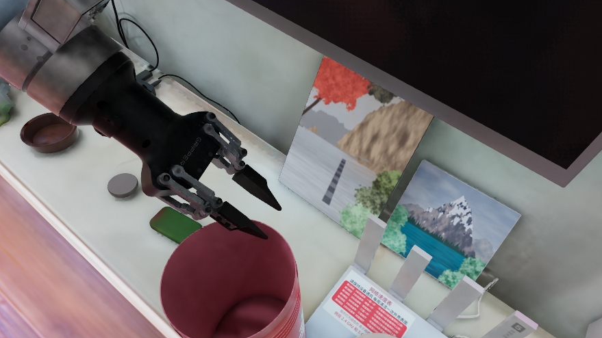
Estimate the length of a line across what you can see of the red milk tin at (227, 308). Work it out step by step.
Real size ≈ 12.7 cm
Opposite edges: (166, 317), (301, 298)
Size in the image = √((301 − 166)² + (317 − 298)²) = 136 px
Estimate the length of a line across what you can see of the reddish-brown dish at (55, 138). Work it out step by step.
Real size ≈ 8.8 cm
Opposite edges: (27, 122), (70, 146)
Size in the image = √((70 − 27)² + (146 − 122)²) = 49 px
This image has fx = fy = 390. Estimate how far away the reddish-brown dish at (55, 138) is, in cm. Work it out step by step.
Depth = focal length × real size ÷ size in the image = 390 × 8.8 ÷ 49 = 70.0 cm
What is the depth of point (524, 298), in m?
0.666
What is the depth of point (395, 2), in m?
0.373
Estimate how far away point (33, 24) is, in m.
0.254
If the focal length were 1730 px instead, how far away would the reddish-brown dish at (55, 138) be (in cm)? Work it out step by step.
Depth = focal length × real size ÷ size in the image = 1730 × 8.8 ÷ 49 = 310.7 cm
